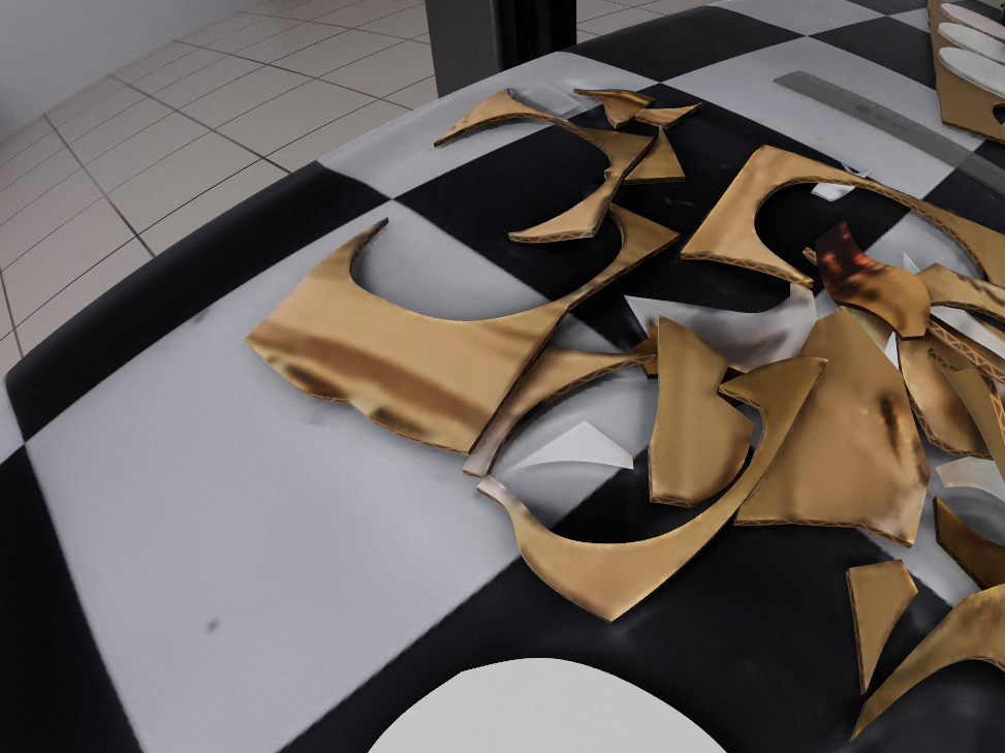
Find the true width of the cardboard scrap near (x=711, y=452). Report lengths in cm. Format: JSON

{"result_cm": 2.1}

Of the curved cardboard scrap near (x=602, y=585) and the curved cardboard offcut near (x=620, y=152), which lies nearer to the camera? Format: JSON

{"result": "curved cardboard scrap"}

